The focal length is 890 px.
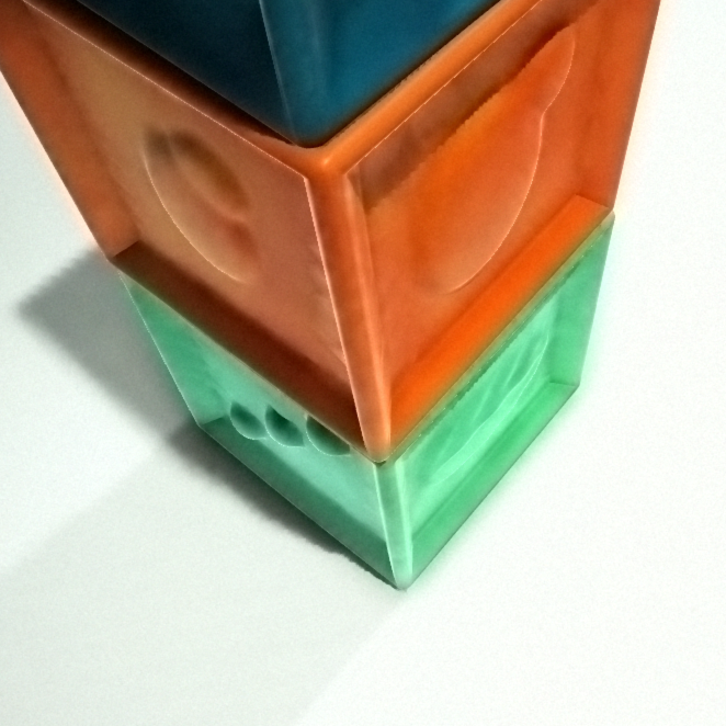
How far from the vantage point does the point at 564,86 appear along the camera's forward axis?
3.95 inches

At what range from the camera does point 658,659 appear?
0.487 feet

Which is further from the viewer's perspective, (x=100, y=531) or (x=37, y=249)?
(x=37, y=249)

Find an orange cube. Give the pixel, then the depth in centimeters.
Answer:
(415, 297), 10.1 centimeters

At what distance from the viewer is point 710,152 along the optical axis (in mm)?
205

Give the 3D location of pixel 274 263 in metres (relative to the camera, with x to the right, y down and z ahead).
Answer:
(-0.009, -0.011, 0.097)

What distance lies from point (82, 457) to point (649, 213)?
13.1cm

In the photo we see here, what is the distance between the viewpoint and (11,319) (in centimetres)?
19.8

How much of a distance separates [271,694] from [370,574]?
26 mm

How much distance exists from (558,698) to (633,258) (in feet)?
0.308

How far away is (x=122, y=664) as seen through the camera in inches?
6.20

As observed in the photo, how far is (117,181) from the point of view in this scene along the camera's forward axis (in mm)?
115

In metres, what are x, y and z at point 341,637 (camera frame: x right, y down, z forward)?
(-0.003, 0.047, 0.156)

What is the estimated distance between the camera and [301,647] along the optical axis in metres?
0.156

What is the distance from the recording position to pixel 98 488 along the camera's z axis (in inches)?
6.89

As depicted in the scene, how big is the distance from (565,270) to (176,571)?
0.293ft
